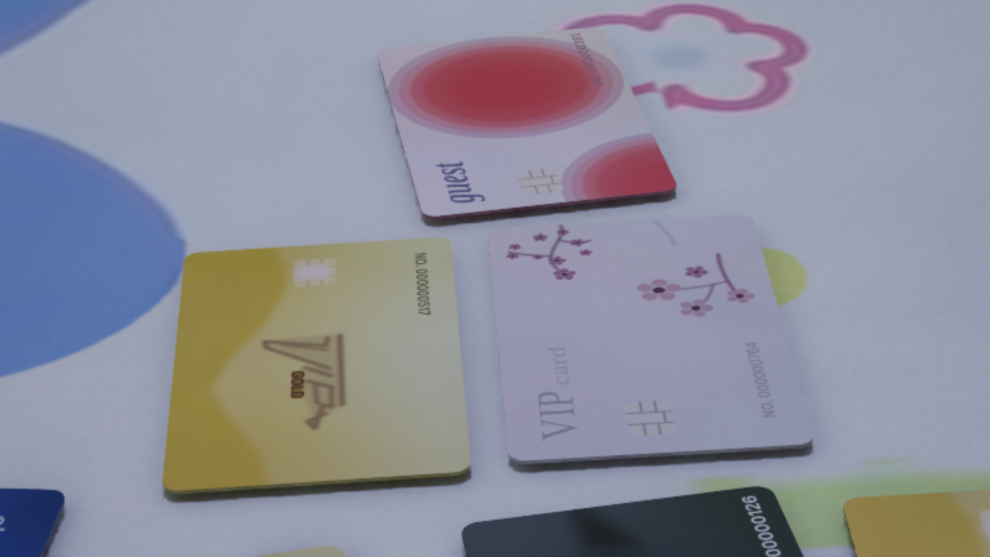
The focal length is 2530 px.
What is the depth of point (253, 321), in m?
0.49
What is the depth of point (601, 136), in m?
0.56
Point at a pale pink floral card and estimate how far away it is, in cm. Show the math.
Pixel: (650, 373)
Endpoints: (498, 347), (784, 330)
Apparent size = √((784 - 498)² + (347 - 330)²) = 287 px
True size ≈ 5.4 cm
Distance from the camera = focal length × true size / apparent size = 2530 × 5.4 / 287 = 47.6 cm
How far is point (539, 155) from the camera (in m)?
0.55
